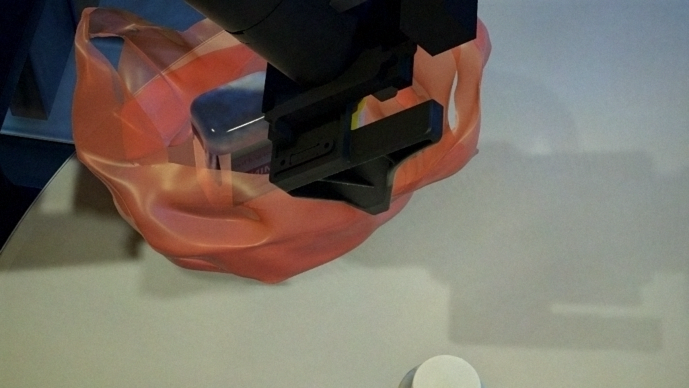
Q1. Need depth of the point at x=394, y=271 from the camera. Give it in m. No need to be exact. Reply in plain English.
A1. 0.95 m.

Q2. At what distance from the camera does the point at x=167, y=364 appear in m? No need to be exact. Reply in plain English.
A2. Its depth is about 0.91 m.

Q3. distance camera the point at x=446, y=345
Give it in m. No need to be exact. Reply in plain English.
A3. Roughly 0.93 m.

Q4. I'd like the distance from the camera to the point at x=242, y=301. Give it in m. No need to be exact. Reply in plain English.
A4. Maybe 0.94 m.

Q5. How far away from the viewer does the point at x=642, y=11 sit in m? No need to be exact. Reply in plain English.
A5. Looks like 1.07 m.

Q6. Would the point at x=649, y=342 be more than 0.4 m from the camera in this shot? True or false?
A6. true

